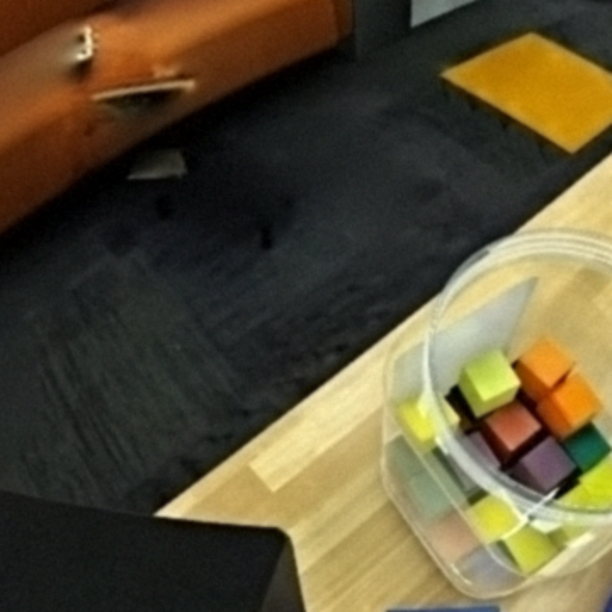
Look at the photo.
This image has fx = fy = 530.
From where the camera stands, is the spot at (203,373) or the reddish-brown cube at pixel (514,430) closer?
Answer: The reddish-brown cube at pixel (514,430).
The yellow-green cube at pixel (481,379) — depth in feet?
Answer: Approximately 0.9 feet.
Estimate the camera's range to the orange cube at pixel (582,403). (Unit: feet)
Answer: Approximately 0.9 feet.
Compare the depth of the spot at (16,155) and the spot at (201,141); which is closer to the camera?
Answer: The spot at (16,155).
